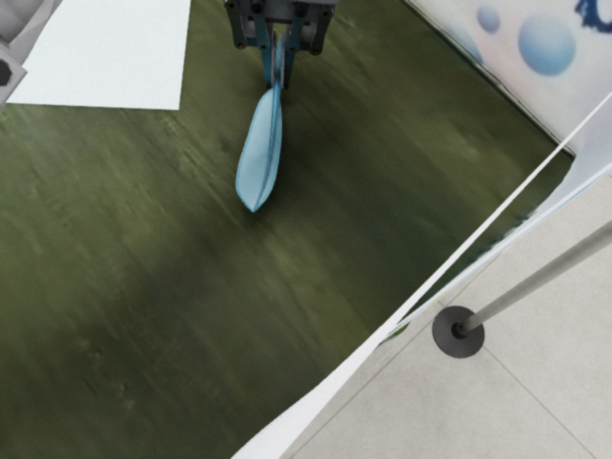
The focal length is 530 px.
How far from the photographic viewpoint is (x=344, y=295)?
47.6 cm

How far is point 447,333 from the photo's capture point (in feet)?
3.969

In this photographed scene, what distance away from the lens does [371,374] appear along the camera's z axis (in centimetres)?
117.7

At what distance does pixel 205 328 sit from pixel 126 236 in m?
0.114

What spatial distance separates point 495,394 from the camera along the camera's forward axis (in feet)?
3.859

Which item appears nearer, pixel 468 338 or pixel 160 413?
pixel 160 413

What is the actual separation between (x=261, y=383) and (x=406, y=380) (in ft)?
2.640

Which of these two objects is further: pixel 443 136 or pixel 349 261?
pixel 443 136

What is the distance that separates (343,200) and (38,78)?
1.096ft

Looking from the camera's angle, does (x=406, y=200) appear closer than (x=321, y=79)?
Yes

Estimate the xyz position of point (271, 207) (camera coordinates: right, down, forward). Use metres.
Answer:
(-0.033, -0.021, 0.505)

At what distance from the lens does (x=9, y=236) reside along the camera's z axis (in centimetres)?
47.9

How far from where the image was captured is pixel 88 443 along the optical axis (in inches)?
16.44

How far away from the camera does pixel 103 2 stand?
23.10 inches

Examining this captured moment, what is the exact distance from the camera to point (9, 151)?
511 mm

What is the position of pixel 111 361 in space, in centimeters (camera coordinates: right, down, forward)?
(-16.1, 10.9, 44.2)

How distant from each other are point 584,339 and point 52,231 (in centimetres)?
118.1
